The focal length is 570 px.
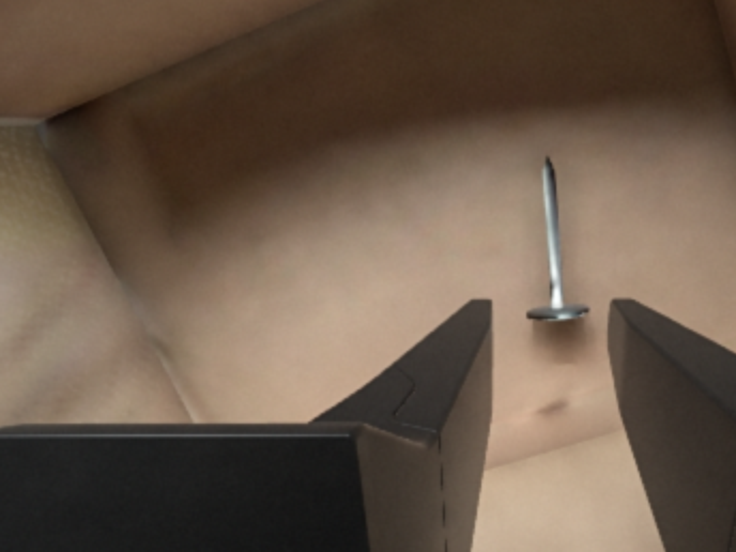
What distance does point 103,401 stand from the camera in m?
0.16

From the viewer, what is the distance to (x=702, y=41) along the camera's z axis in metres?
0.12

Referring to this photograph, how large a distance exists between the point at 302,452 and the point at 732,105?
133mm

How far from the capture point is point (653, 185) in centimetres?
12.9

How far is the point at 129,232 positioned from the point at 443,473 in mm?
134

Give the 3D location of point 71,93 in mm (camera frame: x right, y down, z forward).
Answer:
(-66, -45, 155)

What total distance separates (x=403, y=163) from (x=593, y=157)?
1.89 inches

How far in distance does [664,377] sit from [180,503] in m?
0.06

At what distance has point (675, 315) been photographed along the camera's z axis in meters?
0.14

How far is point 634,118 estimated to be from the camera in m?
0.13

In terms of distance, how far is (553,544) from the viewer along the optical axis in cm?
12.6

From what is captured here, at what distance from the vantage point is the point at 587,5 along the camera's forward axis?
0.403 ft

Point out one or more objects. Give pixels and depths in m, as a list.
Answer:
- silver nail (568, 313): 0.130 m

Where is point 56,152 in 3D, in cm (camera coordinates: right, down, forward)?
(-7.6, -3.3, 17.0)

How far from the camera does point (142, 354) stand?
0.577ft
